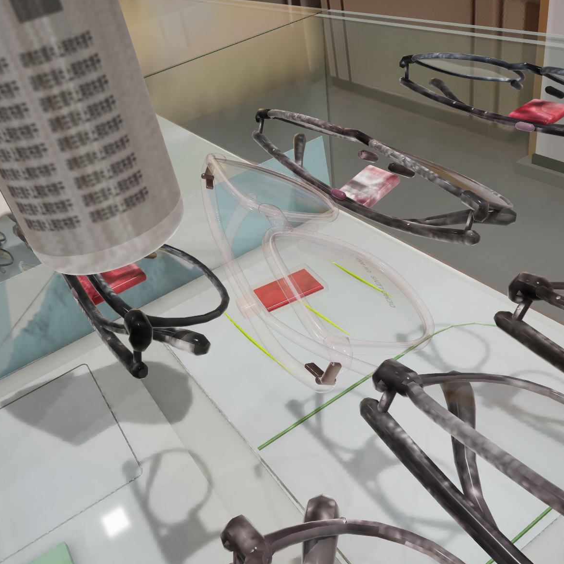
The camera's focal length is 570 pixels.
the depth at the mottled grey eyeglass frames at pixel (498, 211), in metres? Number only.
0.207

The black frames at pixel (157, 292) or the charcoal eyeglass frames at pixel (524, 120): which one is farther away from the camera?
charcoal eyeglass frames

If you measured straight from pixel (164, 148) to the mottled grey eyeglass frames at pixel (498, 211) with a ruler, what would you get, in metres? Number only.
0.137

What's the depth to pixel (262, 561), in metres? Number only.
0.104

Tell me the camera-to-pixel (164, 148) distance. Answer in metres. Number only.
0.113

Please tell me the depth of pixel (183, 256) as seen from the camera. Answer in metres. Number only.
0.228

